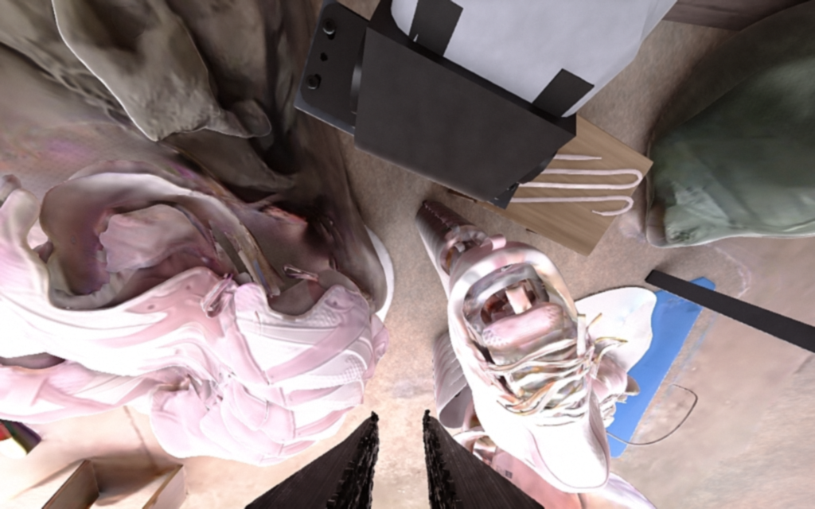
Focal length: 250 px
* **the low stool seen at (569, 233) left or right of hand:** right
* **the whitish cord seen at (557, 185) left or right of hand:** right
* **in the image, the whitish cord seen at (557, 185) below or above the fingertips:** above
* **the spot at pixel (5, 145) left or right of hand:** left
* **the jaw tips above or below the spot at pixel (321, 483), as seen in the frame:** above
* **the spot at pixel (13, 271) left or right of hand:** left
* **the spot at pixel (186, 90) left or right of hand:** left
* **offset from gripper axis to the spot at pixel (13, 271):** left by 20.8cm, up by 7.7cm
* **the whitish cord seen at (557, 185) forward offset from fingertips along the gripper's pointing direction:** 29.2cm
